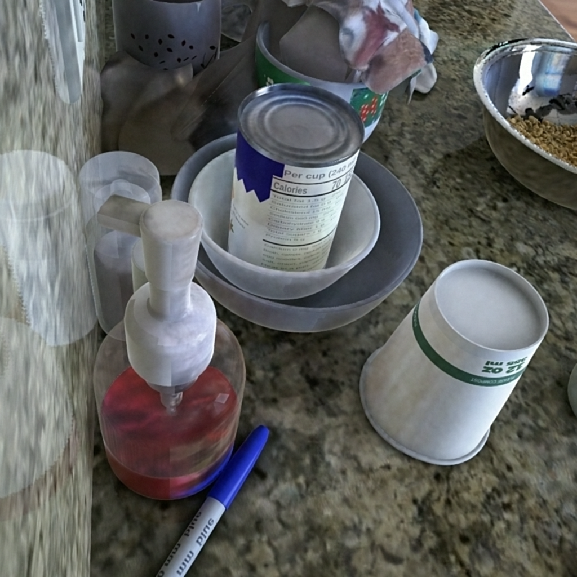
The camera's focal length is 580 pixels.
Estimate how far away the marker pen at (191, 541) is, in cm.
31.6
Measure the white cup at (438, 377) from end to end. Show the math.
Actual size ~ 13.0 cm
Opposite edges: (398, 450), (502, 264)
Size in the image = sqrt((502 - 398)**2 + (450 - 264)**2) = 213 px
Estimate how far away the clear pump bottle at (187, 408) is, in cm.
26.6
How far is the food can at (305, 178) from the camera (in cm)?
35.0
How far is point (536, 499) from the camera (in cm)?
35.5
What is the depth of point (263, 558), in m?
0.31
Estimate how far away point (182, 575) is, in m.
0.29
